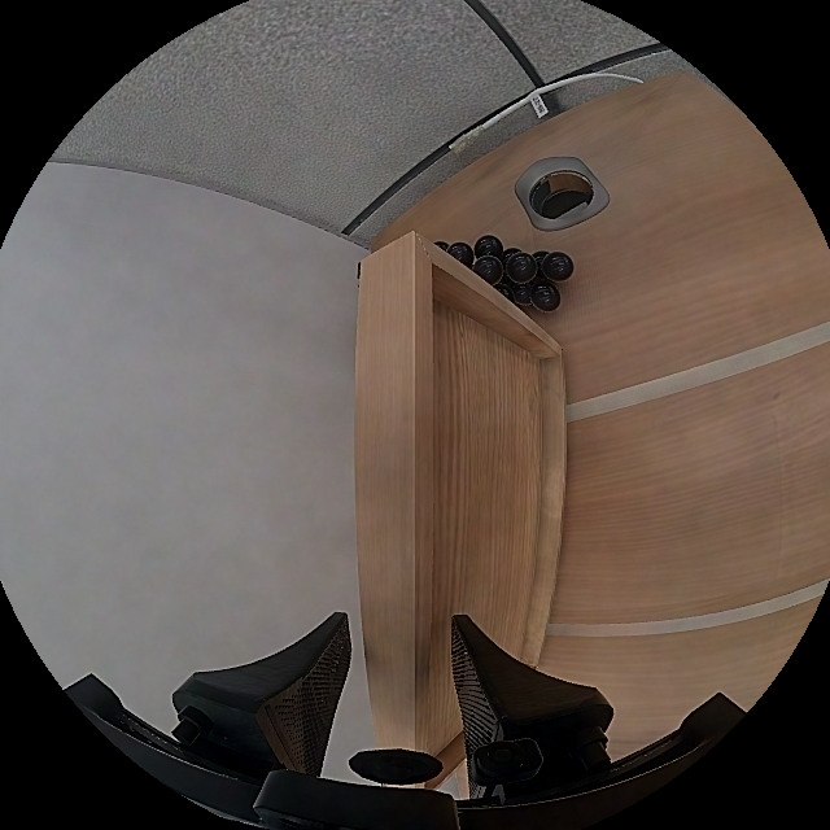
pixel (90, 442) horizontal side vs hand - Left.
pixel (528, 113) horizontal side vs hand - Right.
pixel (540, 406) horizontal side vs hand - Right.
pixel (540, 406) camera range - 7.6 in.
